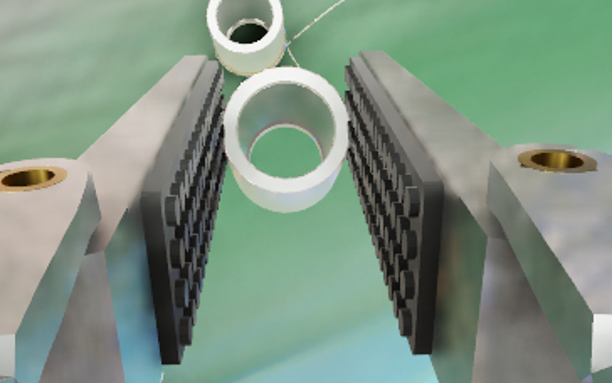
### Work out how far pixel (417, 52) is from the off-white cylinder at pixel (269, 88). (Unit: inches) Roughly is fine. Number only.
5

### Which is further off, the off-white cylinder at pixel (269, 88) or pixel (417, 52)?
pixel (417, 52)

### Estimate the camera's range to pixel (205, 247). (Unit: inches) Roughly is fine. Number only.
4

